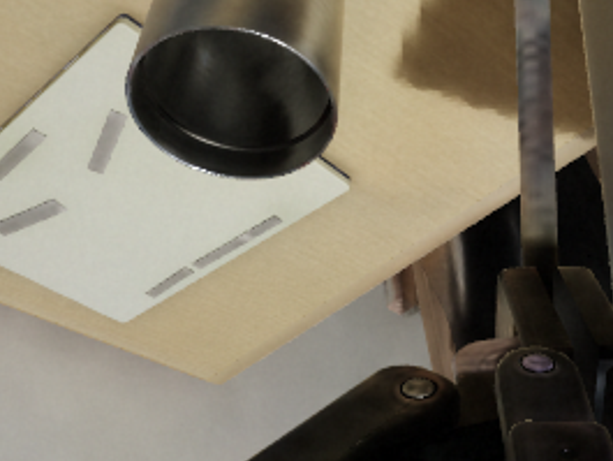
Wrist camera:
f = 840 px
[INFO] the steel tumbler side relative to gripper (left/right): Left.
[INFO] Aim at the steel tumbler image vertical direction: Up.
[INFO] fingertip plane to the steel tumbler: 9 inches.
